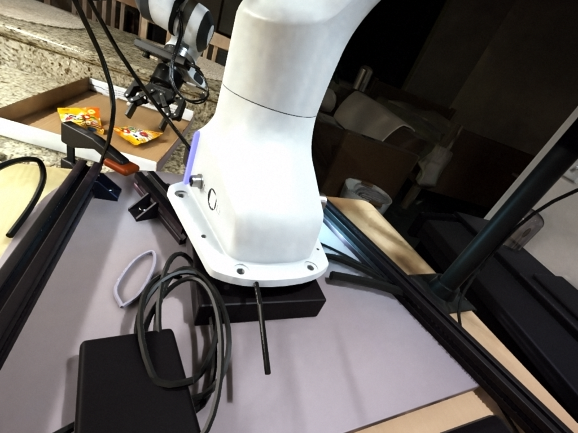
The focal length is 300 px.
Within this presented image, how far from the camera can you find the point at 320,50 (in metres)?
0.275

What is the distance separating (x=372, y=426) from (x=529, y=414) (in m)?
0.177

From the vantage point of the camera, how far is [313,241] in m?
0.326

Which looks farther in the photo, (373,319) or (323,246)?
(323,246)

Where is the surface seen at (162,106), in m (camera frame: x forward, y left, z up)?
(0.802, 0.336, 0.293)

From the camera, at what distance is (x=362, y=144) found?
8.122 feet

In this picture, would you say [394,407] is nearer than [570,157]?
Yes

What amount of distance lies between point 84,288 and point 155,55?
66.9 centimetres

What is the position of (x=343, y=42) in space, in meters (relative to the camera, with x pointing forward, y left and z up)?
(0.290, -0.052, 0.167)

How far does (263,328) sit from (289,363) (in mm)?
69

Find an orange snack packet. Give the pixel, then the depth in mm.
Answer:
[135,138], 753 mm

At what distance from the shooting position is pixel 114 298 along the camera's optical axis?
0.939 ft

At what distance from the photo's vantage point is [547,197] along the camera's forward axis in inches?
49.91

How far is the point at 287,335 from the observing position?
31.8cm

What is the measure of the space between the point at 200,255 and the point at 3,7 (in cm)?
121.1

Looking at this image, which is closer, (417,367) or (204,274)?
(204,274)

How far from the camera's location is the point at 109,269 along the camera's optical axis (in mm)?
310

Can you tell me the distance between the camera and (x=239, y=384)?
0.261 metres
